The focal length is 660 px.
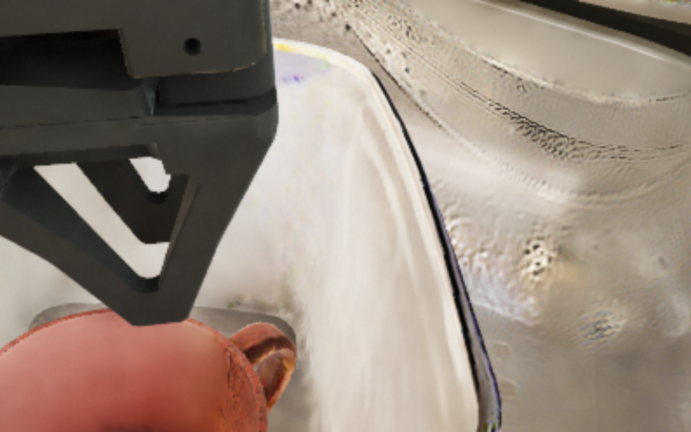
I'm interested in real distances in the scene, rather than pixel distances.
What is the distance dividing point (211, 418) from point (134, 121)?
0.446ft

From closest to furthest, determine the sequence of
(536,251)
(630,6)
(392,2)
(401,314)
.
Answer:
(401,314) < (630,6) < (392,2) < (536,251)

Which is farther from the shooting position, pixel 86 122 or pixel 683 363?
pixel 683 363

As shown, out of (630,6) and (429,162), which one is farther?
(429,162)

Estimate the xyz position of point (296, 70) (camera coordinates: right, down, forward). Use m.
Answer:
(-0.017, -0.050, 0.226)

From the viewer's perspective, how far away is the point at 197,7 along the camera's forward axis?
3.36 inches

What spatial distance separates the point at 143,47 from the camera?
8.8 centimetres

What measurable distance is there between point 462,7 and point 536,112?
61mm

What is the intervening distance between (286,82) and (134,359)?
104 millimetres

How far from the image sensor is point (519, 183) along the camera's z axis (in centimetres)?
33.3

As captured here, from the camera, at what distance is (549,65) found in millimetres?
303

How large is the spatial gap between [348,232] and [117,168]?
0.267 ft

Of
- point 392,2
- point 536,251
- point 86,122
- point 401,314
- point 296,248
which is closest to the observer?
point 86,122

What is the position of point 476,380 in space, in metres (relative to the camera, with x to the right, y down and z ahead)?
(0.023, 0.030, 0.120)

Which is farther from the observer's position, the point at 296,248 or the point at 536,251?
the point at 536,251

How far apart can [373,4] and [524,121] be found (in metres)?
0.091

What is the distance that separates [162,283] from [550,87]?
21.8 centimetres

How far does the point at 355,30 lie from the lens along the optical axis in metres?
0.318

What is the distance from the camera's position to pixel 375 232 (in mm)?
199

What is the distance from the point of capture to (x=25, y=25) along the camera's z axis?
83 mm

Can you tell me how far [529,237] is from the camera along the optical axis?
1.092 feet

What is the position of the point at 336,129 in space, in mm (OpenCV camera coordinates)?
(-3, -30, 230)

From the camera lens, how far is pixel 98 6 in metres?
0.083
